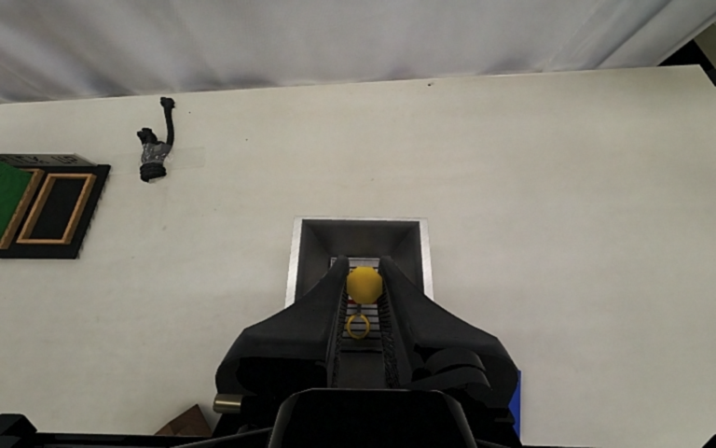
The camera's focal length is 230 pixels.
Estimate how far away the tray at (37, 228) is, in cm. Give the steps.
True span ≈ 12.7 cm
Edges: (55, 152), (55, 259)
Span in the image = 259 - 152 = 107 px
Distance = focal length * true span / span in the image = 230 * 12.7 / 107 = 27.3 cm
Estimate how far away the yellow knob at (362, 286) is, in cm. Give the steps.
True span ≈ 1.5 cm
Edges: (351, 298), (377, 272)
Span in the image = sqrt((377 - 351)^2 + (298 - 272)^2) = 37 px
Distance = focal length * true span / span in the image = 230 * 1.5 / 37 = 9.3 cm
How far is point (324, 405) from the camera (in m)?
0.02
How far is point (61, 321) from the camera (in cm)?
24.4
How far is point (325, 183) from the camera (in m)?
0.29
